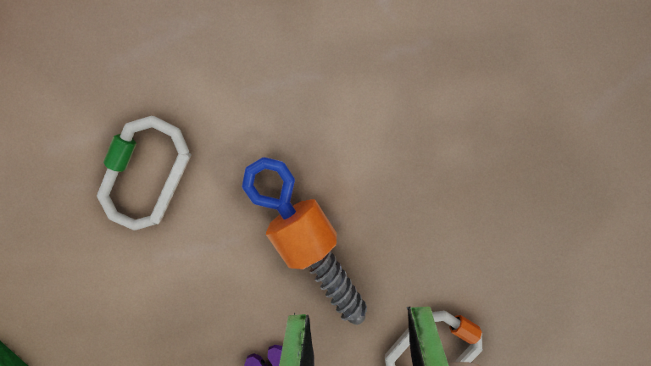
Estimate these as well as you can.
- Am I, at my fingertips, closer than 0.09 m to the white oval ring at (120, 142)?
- No
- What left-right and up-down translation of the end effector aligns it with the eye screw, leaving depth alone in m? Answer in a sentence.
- Lining the jaws up with the eye screw requires a translation of 0.027 m to the left and 0.029 m up.
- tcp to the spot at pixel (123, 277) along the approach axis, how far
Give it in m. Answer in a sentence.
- Ignoring sideways offset, the spot at pixel (123, 277) is ahead of the fingertips along the tool axis by 0.056 m.
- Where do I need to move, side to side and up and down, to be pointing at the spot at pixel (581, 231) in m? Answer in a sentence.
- To center the spot at pixel (581, 231) on the tool axis, the gripper moves 0.112 m to the right and 0.020 m up.
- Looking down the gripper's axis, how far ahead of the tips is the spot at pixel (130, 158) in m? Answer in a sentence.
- The forward offset of the spot at pixel (130, 158) from the gripper's fingertips along the gripper's axis is 0.055 m.
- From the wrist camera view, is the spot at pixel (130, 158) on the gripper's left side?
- Yes
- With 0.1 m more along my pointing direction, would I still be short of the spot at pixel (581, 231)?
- No
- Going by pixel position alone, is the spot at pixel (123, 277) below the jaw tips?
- No.
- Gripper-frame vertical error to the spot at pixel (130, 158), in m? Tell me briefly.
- Move 0.056 m up.
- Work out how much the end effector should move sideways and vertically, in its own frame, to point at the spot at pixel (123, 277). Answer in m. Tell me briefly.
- Move 0.124 m to the left and 0.011 m down.
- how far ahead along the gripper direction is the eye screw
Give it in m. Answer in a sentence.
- Projected onto the approach axis, the distance from the fingertips to the eye screw comes to 0.028 m.
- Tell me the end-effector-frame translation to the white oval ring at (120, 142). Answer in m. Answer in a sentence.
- Move 0.108 m to the left, 0.065 m up and 0.045 m forward.
